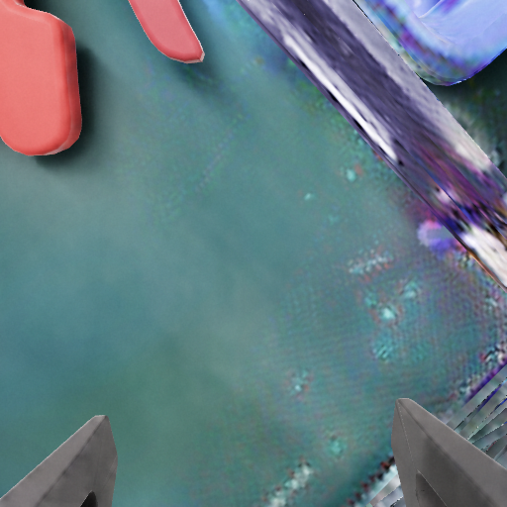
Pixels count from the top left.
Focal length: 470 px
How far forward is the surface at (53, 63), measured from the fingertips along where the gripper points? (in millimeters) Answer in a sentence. Measured along the approach axis, the fingertips are short of the surface at (53, 63) by 127 mm.
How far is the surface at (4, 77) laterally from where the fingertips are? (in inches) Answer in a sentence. The side-to-side move that centers the gripper on the surface at (4, 77) is 3.8 in to the left.
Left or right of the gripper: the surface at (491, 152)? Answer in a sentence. To grasp the surface at (491, 152), the jaws have to slide right.
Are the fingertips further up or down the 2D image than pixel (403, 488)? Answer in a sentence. The fingertips are further up in the 2D image.
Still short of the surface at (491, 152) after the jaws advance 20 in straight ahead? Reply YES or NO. NO
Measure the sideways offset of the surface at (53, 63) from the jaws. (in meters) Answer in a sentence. The side offset from the fingertips to the surface at (53, 63) works out to 0.076 m to the left.
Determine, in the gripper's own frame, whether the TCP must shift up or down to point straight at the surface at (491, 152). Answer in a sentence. In the gripper frame, the vertical direction toward the surface at (491, 152) is up.
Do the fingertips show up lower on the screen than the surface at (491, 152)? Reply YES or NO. YES.
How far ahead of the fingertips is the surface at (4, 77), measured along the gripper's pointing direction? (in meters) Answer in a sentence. The fingertips would come level with the surface at (4, 77) after a forward move of 0.127 m.
